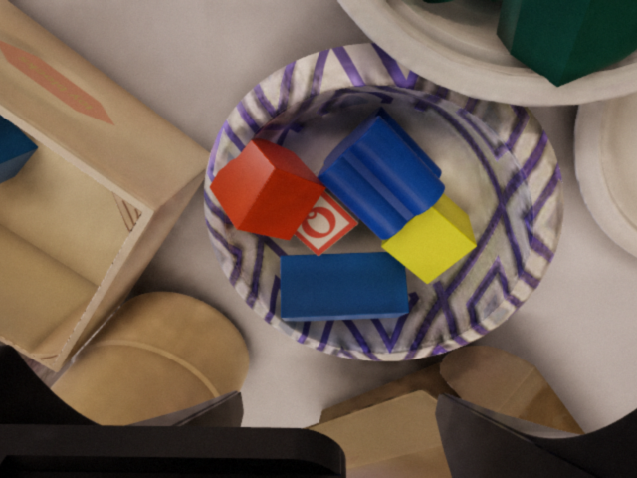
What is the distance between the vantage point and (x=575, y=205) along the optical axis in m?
0.190

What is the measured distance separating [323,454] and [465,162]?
0.172 metres

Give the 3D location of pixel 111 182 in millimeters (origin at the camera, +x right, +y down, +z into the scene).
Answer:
(-77, -21, 157)

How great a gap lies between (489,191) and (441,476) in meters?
0.163

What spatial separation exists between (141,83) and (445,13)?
141mm

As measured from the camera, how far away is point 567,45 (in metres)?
0.104

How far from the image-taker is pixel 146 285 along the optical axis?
266 mm

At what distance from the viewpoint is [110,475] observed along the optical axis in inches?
1.42

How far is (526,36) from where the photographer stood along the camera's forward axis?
0.111m

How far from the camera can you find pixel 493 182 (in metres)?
0.180

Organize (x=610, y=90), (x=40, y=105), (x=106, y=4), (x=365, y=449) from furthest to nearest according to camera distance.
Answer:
(x=365, y=449), (x=106, y=4), (x=40, y=105), (x=610, y=90)

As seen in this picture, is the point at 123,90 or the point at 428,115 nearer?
the point at 428,115

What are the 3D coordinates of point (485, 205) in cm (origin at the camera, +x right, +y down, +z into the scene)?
(7.8, -1.6, 19.0)

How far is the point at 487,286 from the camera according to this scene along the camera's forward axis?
0.188 meters

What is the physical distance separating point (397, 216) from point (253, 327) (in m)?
0.140

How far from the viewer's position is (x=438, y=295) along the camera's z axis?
21.1 centimetres

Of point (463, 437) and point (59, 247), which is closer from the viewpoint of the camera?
point (463, 437)
